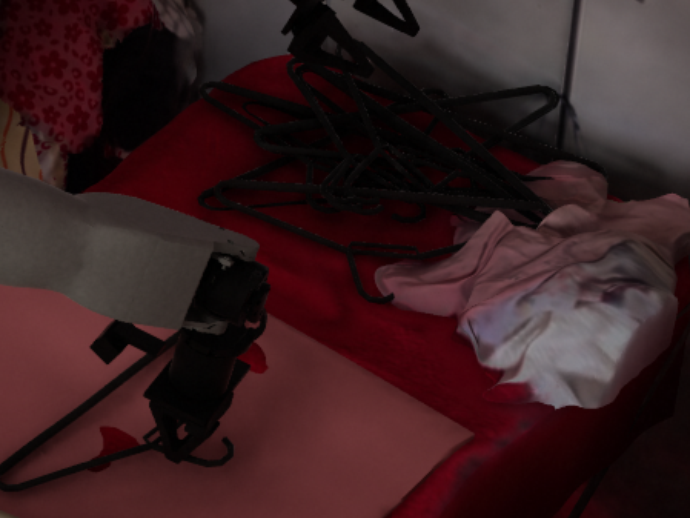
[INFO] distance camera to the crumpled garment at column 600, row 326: 4.52 meters
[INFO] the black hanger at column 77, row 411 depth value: 4.42 meters
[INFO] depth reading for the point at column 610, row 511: 5.24 meters
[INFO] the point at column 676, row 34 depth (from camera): 4.82 meters
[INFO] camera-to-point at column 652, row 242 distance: 4.69 meters
